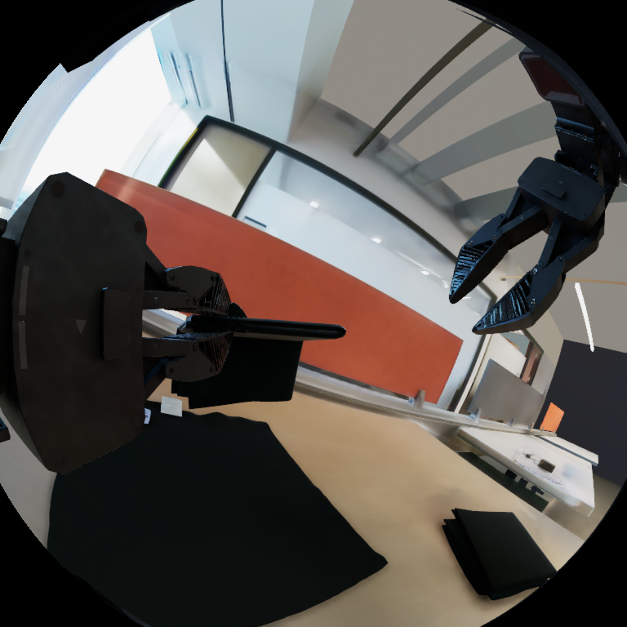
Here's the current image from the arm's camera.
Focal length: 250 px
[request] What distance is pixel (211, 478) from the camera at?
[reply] 22 cm
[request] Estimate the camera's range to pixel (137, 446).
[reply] 20 cm
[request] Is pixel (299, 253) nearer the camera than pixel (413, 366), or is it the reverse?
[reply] Pixel (299, 253)
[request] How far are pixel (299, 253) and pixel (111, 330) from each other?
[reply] 66 cm
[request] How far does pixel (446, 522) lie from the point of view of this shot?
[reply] 24 cm
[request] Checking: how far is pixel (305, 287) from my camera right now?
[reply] 71 cm
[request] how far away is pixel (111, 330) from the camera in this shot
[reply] 5 cm
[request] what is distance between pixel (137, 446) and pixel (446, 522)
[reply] 44 cm
